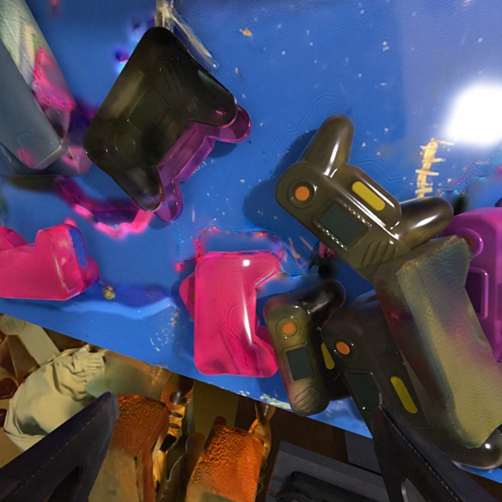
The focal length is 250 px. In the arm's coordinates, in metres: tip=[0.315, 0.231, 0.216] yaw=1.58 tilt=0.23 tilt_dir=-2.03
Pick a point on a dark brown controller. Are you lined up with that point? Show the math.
Dark brown controller: at (349, 233)
Going straight down, the gripper lands at: (286, 272)
Error right in the picture ~ 0.043 m
Error up in the picture ~ 0.051 m
Picture right, in the arm's axes = (cos(yaw), sin(yaw)) = (cos(1.58), sin(1.58)) = (-0.009, 1.000)
Picture up, in the arm's axes = (-sin(yaw), cos(yaw)) = (-1.000, -0.009)
Move = error right * picture right + error up * picture up = 0.043 * (-0.009, 1.000) + 0.051 * (-1.000, -0.009) = (-0.051, 0.043) m
New position = tip + move = (0.315, 0.231) + (-0.051, 0.043) = (0.264, 0.274) m
Length of the move = sqrt((-0.051)**2 + 0.043**2) = 0.067 m
Lined up (within 0.02 m)? 0.067 >= 0.02, so no
